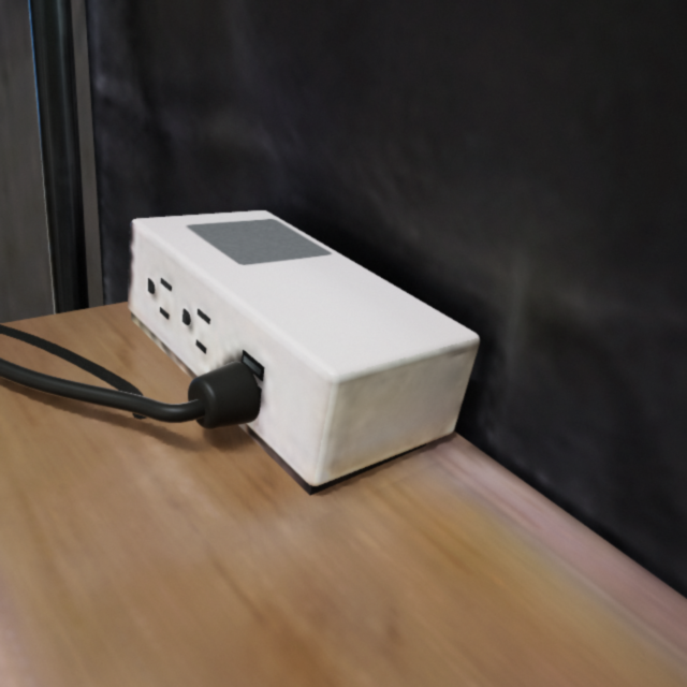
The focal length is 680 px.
Give me the range from the camera to the white power outlet box located at (203,294). (Unit: centimetres) Reply in plain English.
=> The camera is 24.9 centimeters from the white power outlet box located at (203,294).
Which sits closer to the camera, the point at (217,473) or the point at (69,71), in this frame? Reply in plain English.
=> The point at (217,473) is nearer the lens.
Work out how far the point at (359,6) is from the camera's viewpoint. (Unit: centimetres) Reply in plain English.
=> Close to 24.7 centimeters.
For the log: distance between the white power outlet box located at (203,294) and the point at (483,263)? (Unit: centimetres) Reply in plain English.
=> About 10.3 centimeters apart.
Straight-line distance, the point at (340,423) to the point at (69,71)? (Unit: centimetres) Reply in plain English.
=> Just about 29.1 centimeters.
Compute the depth of the point at (483,263) in camera coordinates. (Unit: centimetres) Reply in plain English.
=> 24.9 centimeters.
I want to know how far the point at (529,567) is from the camera. (Unit: centimetres) Reply in plain English.
=> 20.9 centimeters or so.
